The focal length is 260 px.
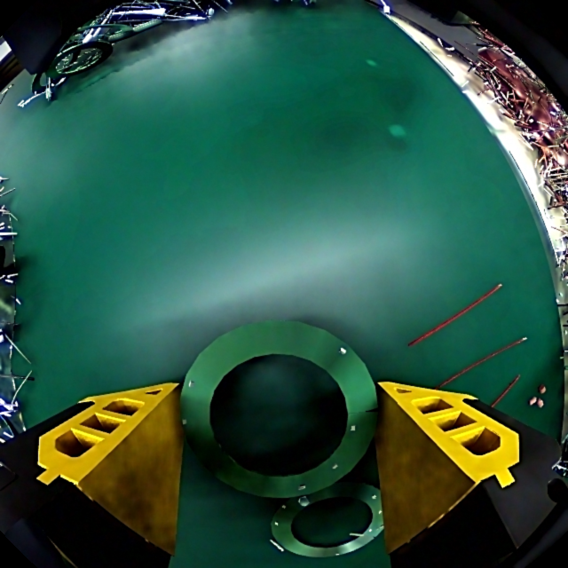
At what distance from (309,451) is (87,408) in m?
0.098

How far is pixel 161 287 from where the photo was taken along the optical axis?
0.382ft

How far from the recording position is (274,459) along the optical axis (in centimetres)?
10.6

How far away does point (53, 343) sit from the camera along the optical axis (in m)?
0.112

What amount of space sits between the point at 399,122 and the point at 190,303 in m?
0.162

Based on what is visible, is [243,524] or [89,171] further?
[89,171]

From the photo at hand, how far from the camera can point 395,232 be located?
0.394 ft

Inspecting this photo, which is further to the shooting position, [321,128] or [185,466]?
[321,128]

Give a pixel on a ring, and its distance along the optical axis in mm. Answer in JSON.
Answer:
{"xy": [261, 340], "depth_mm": 80}

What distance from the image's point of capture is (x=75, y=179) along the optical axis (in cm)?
12.5

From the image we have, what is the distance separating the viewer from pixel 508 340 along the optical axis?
113mm

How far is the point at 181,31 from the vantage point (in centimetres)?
14.6

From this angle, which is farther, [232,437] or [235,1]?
[235,1]

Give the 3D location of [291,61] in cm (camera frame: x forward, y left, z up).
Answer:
(13.7, -0.5, 15.8)

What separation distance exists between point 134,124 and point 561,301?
337 millimetres

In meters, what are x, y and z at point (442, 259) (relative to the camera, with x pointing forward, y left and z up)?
(0.119, -0.083, 0.013)

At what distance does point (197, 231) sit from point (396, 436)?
11.8 cm

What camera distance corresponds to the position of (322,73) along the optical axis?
0.443 ft
